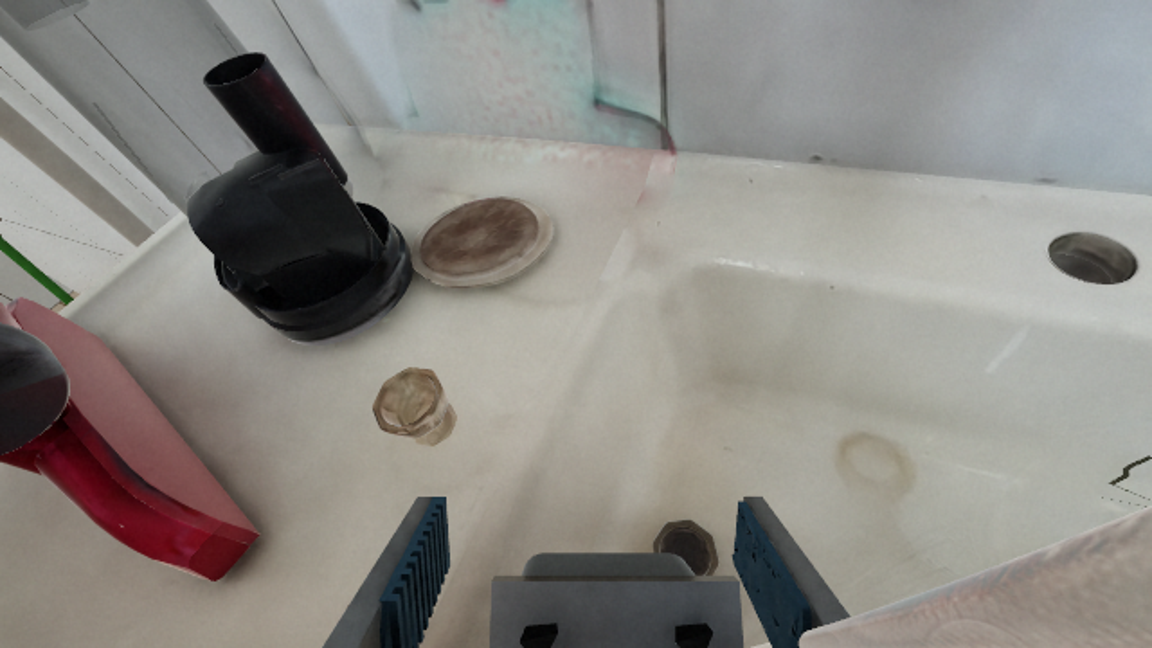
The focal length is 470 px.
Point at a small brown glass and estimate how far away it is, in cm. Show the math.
Location: (396, 411)
Edges: (395, 374), (430, 446)
Apparent span = √((430 - 395)² + (446 - 374)²) = 80 px
Actual span ≈ 4.2 cm
Distance = focal length · actual span / apparent span = 470 · 4.2 / 80 = 24.7 cm
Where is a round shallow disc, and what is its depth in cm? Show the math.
Location: (440, 251)
Edges: (412, 257), (552, 229)
Apparent span = √((552 - 412)² + (257 - 229)²) = 143 px
Actual span ≈ 9.9 cm
Distance = focal length · actual span / apparent span = 470 · 9.9 / 143 = 32.5 cm
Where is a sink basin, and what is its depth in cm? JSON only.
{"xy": [1030, 287], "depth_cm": 23.0}
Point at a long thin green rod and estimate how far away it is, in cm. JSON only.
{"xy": [62, 296], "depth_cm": 120.4}
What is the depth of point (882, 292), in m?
0.249
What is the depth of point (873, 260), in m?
0.256
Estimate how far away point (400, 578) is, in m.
0.110
